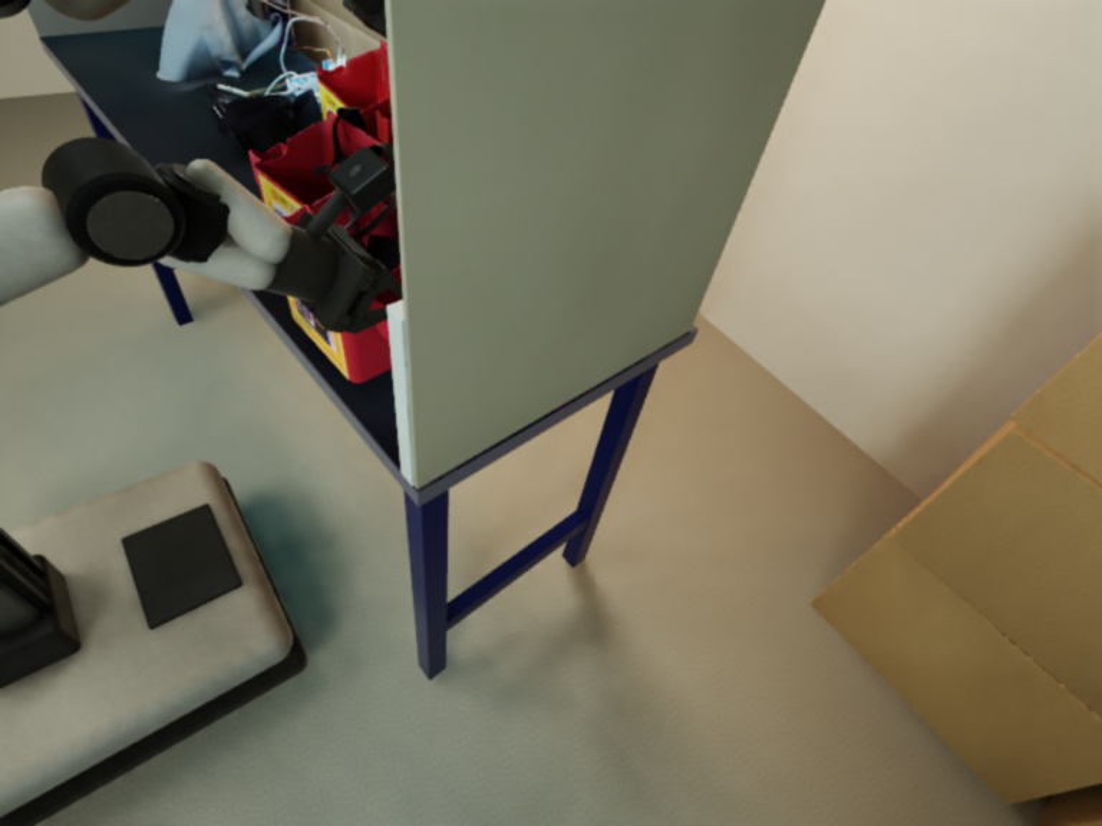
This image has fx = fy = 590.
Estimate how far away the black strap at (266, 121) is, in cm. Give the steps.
Actual span: about 11.9 cm
Opposite edges: (225, 131), (292, 116)
Span in pixels = sqrt((292 - 225)^2 + (131 - 116)^2) = 69 px
Depth = focal length * actual span / span in pixels = 590 * 11.9 / 69 = 101.8 cm
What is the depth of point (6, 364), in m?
1.561
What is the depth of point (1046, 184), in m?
1.212
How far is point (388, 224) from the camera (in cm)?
66.8
